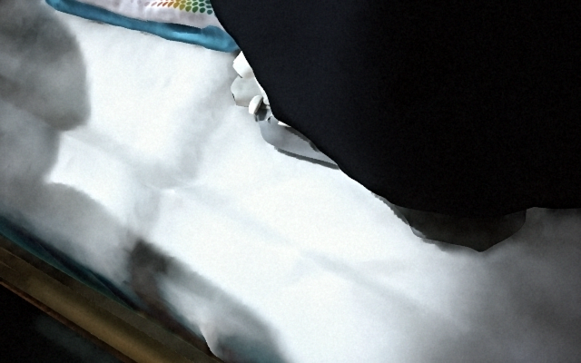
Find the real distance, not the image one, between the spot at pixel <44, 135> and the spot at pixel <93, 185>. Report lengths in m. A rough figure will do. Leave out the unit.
0.09

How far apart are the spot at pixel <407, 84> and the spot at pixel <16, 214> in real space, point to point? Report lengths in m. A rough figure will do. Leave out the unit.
0.41

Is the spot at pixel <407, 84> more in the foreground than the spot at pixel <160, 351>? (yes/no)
yes

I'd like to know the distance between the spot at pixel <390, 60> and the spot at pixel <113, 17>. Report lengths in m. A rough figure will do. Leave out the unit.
0.38

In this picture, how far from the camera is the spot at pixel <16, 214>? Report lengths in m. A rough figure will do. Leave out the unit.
0.74

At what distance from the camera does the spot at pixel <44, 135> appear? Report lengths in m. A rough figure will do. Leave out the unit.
0.77

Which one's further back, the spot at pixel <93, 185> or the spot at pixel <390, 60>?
spot at pixel <93, 185>

